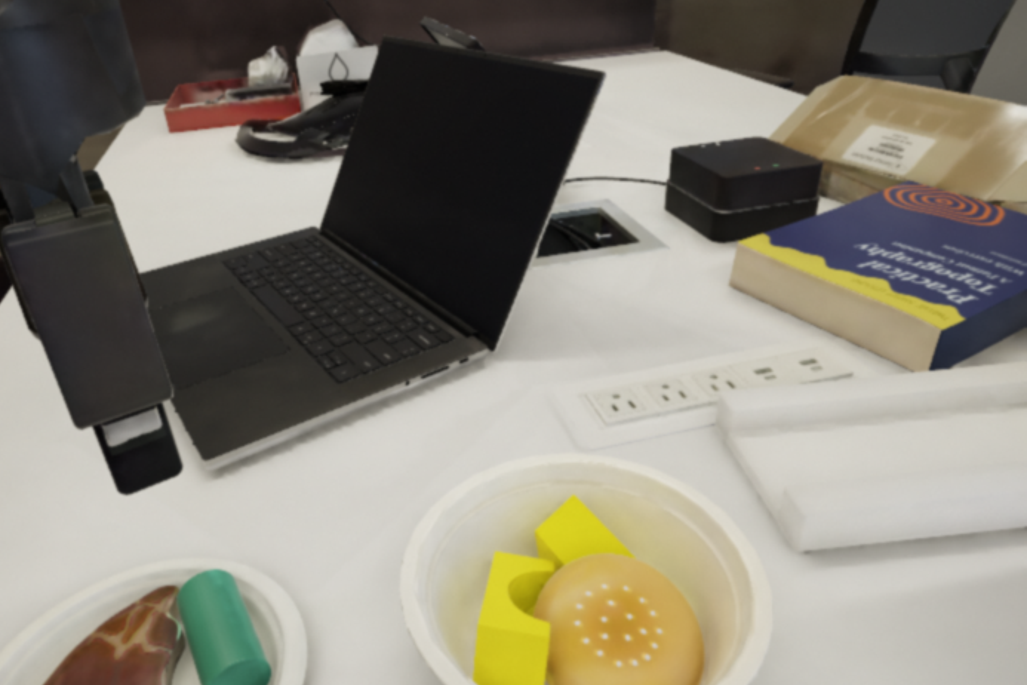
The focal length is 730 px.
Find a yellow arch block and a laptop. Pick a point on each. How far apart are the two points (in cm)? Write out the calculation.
Yellow arch block: at (522, 580), depth ≈ 33.7 cm
Laptop: at (349, 318), depth ≈ 62.2 cm
Offset in the image plane ≈ 17.4 cm
Depth offset = 62.2 − 33.7 = 28.5 cm
Straight-line distance = √(offset in the image plane² + depth offset²) = √(17.4² + 28.5²) = 33.4 cm
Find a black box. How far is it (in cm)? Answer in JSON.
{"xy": [729, 196], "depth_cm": 71.9}
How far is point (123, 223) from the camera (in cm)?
91.6
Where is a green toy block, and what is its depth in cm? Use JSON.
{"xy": [233, 647], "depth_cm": 32.1}
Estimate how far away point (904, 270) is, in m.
0.57
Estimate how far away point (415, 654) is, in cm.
34.8
